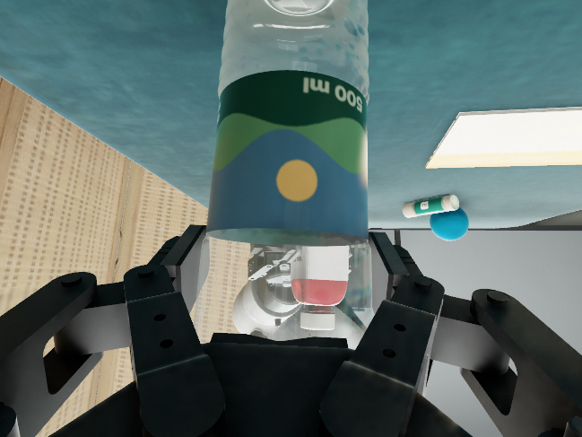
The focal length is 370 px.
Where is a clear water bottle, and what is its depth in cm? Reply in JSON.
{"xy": [283, 235], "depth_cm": 11.8}
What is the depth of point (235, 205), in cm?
12.6
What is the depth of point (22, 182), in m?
0.648
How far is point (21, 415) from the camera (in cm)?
7.9
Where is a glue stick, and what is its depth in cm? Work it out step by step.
Pixel: (452, 204)
Edges: (414, 208), (458, 201)
Apparent span = sqrt((458 - 414)^2 + (208 - 201)^2) = 45 px
Physical span: about 7.2 cm
Depth = focal length * physical span / apparent span = 370 * 7.2 / 45 = 59.2 cm
